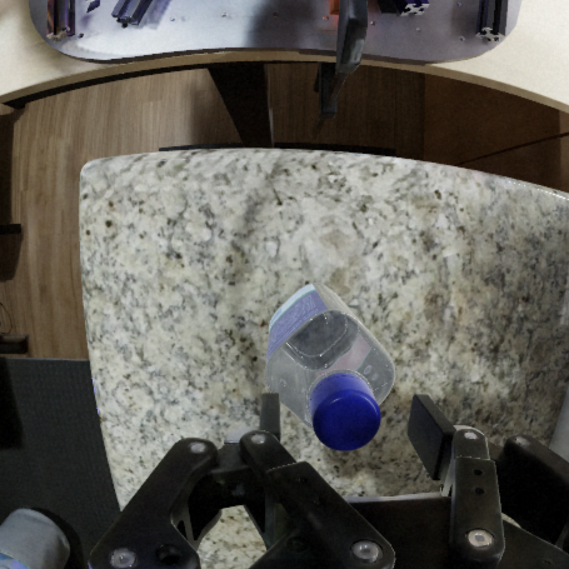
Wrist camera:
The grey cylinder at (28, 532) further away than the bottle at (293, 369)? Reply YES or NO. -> YES.
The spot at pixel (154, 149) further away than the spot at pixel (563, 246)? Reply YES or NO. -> YES.
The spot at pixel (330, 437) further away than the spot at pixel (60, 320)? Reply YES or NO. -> NO.
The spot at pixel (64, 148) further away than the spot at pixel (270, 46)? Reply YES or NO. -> YES.
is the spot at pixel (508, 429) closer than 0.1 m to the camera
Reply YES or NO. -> NO.
